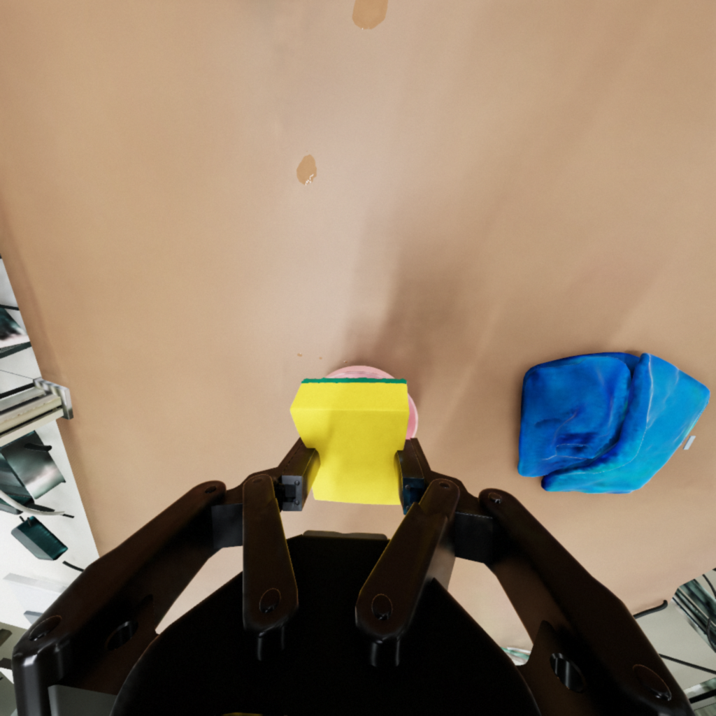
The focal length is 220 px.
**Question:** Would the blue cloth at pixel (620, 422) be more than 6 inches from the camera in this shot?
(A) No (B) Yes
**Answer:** B

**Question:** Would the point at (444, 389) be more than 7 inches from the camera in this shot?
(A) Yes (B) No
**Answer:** A

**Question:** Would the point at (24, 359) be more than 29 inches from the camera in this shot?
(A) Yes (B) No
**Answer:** B

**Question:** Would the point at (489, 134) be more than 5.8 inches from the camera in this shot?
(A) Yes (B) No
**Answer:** A

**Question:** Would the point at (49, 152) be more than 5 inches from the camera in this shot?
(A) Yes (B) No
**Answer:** A

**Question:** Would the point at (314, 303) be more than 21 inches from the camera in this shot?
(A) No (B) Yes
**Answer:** A

